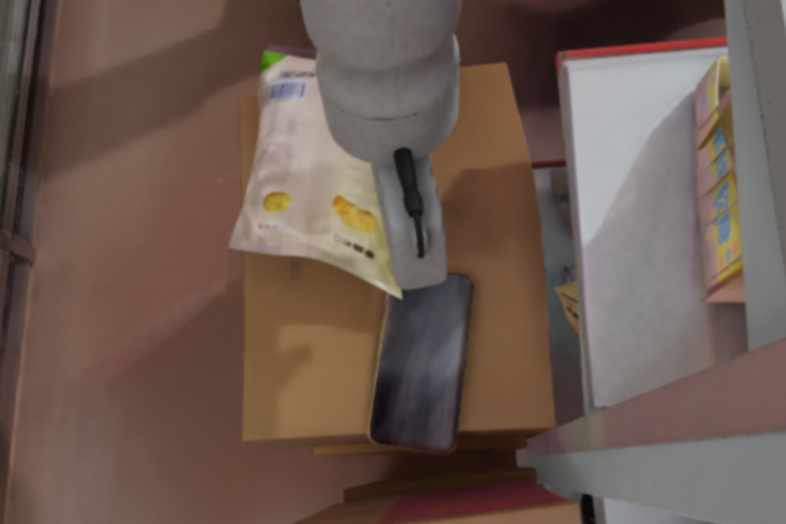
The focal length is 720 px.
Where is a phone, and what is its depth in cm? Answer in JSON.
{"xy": [407, 411], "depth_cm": 65.2}
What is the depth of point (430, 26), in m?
0.370
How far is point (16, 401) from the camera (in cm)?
119.2
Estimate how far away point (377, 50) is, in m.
0.374
